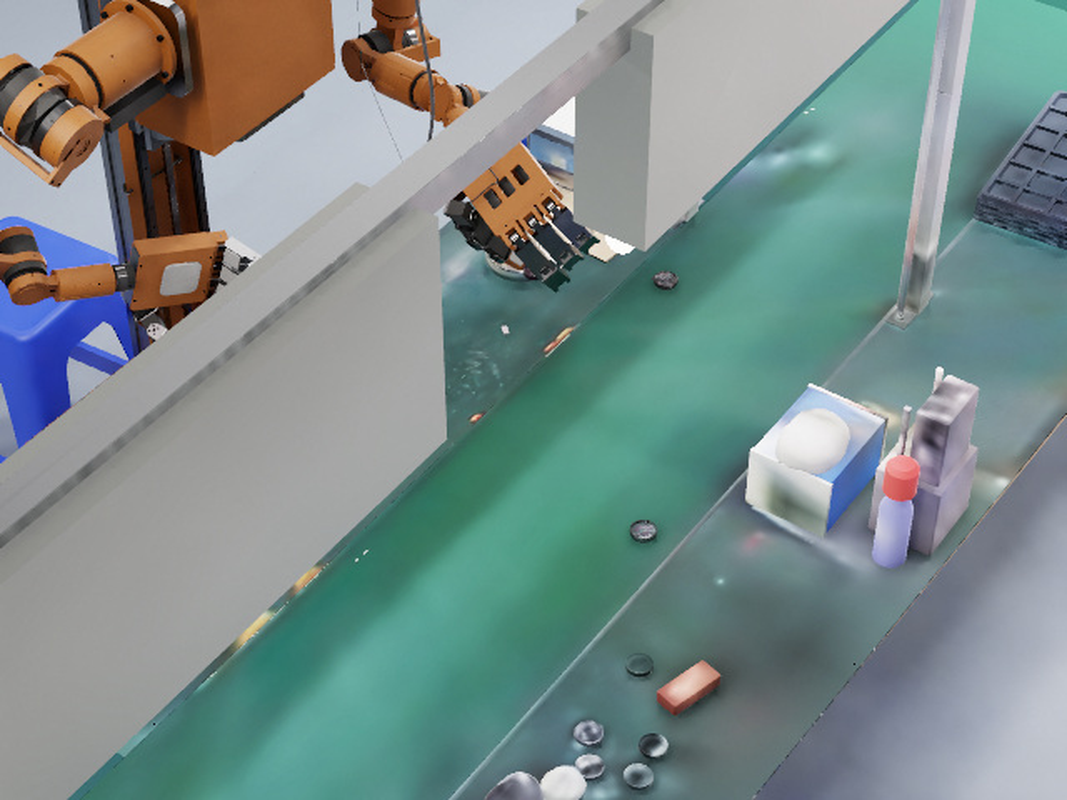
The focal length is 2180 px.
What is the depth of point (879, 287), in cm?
352.0
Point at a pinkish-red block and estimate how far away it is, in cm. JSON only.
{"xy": [692, 690], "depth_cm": 286.1}
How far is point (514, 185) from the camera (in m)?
3.34
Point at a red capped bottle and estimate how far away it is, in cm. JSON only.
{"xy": [897, 474], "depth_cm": 294.1}
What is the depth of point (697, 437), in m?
3.26
